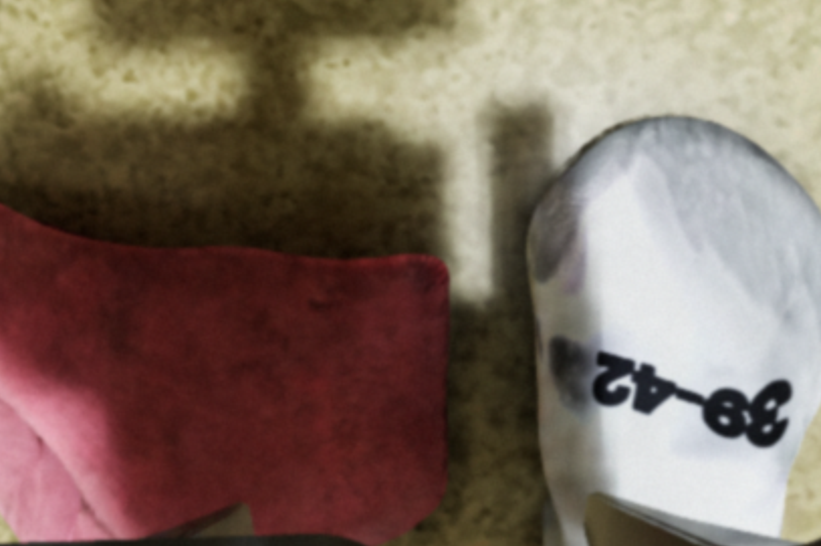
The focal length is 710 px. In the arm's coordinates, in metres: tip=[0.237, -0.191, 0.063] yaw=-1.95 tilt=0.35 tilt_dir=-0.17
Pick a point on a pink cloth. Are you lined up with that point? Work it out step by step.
Pink cloth: pixel (200, 337)
Going straight down, the gripper lands at: (427, 421)
Error right in the image ≈ -0.056 m
Error up in the image ≈ 0.033 m
Image right, in the arm's axes = (cos(yaw), sin(yaw)) = (cos(-1.95), sin(-1.95)) = (-0.370, -0.929)
Image up, in the arm's axes = (-sin(yaw), cos(yaw)) = (0.929, -0.370)
Move = error right × image right + error up × image up = -0.056 × (-0.370, -0.929) + 0.033 × (0.929, -0.370) = (0.051, 0.040) m
Goal = tip + move = (0.237, -0.191) + (0.051, 0.040) = (0.288, -0.151) m
Distance to move = √(0.051² + 0.040²) = 0.065 m
Lined up (within 0.02 m)? 0.065 ≥ 0.02, so no
